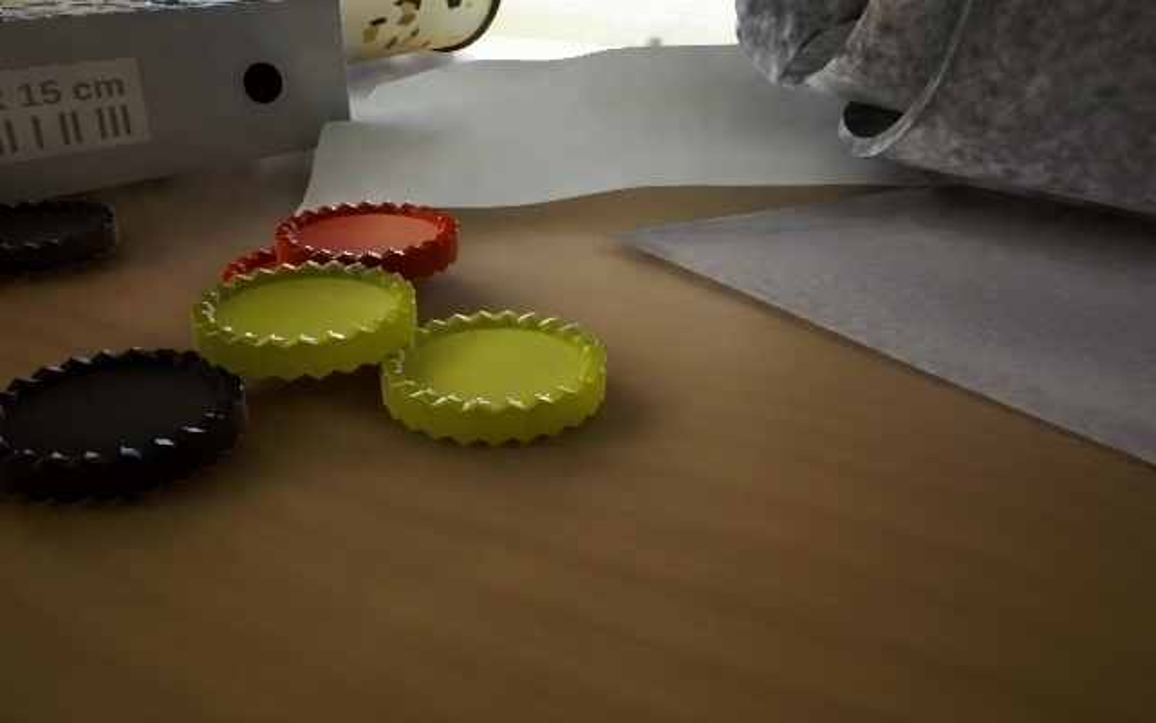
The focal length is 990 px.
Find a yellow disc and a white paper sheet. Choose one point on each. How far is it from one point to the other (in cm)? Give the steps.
Yellow disc: pixel (452, 387), depth ≈ 13.6 cm
White paper sheet: pixel (979, 324), depth ≈ 16.5 cm
Offset across the image ≈ 8.5 cm
Depth offset = 16.5 - 13.6 = 2.9 cm
Distance = sqrt(offset across the image^2 + depth offset^2) = sqrt(8.5^2 + 2.9^2) = 9.0 cm
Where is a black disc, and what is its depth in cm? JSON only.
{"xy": [185, 425], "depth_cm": 12.6}
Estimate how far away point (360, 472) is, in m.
0.125
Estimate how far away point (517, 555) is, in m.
0.110
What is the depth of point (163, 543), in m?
0.111
